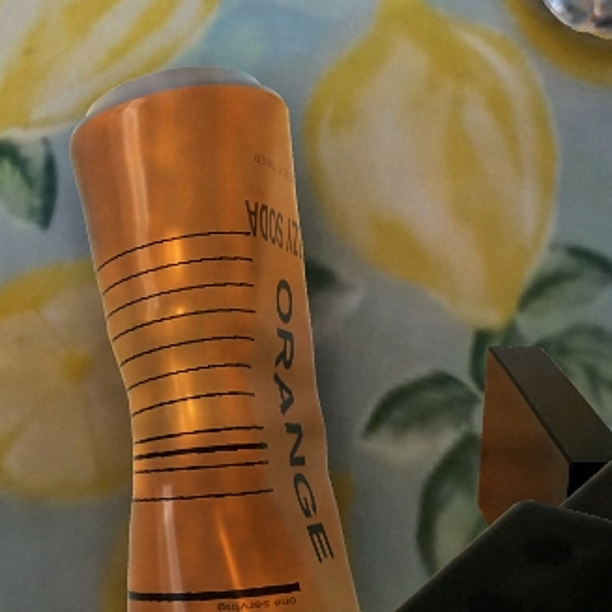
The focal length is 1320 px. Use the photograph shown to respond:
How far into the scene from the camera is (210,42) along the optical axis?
37.5 cm

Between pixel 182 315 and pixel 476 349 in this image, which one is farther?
pixel 476 349

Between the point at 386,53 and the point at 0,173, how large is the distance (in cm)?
11.5

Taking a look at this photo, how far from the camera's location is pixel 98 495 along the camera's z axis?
0.35 m

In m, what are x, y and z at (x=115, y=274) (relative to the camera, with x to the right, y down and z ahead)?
(-0.044, -0.007, 0.305)

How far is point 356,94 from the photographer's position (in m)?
0.38

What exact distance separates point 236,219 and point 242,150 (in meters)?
0.02

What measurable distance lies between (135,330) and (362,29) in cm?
13.0

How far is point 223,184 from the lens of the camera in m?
0.31

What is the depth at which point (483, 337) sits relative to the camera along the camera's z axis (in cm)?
36.7

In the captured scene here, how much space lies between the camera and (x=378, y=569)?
1.163 feet

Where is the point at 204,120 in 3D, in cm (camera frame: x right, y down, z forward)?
(-2.4, -4.4, 31.0)

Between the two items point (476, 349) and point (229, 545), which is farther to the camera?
point (476, 349)

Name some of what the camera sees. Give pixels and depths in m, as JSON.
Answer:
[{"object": "orange can", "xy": [182, 146], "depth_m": 0.307}]

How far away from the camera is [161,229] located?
30.1 cm

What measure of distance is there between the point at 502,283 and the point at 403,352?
1.34 inches

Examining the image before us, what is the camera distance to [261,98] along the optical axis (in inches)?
12.64

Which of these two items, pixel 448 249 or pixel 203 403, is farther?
pixel 448 249
